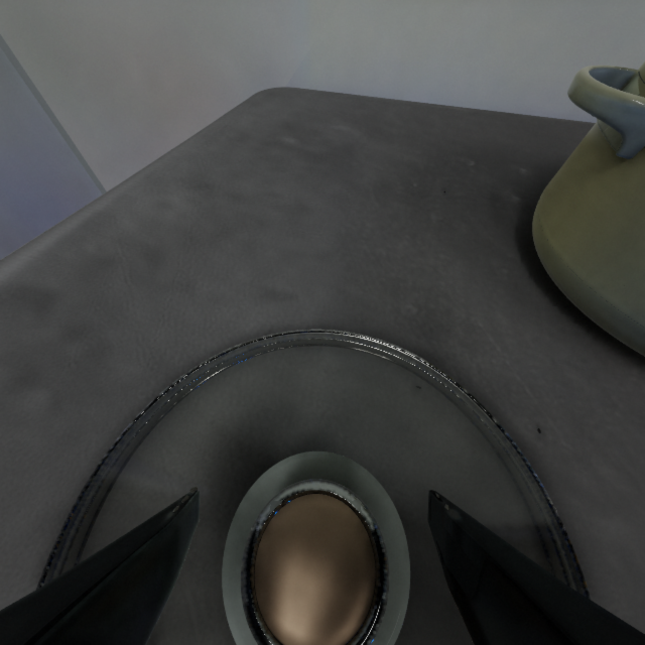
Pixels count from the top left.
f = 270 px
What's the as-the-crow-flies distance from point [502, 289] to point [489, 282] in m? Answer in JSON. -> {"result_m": 0.011}
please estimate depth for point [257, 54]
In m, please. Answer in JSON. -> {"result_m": 0.500}
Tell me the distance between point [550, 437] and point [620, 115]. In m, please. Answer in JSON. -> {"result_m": 0.180}
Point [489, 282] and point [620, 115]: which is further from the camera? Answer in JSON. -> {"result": "point [489, 282]"}
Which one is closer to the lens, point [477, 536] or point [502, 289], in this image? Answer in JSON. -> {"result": "point [477, 536]"}
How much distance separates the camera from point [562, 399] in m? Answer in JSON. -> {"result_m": 0.174}
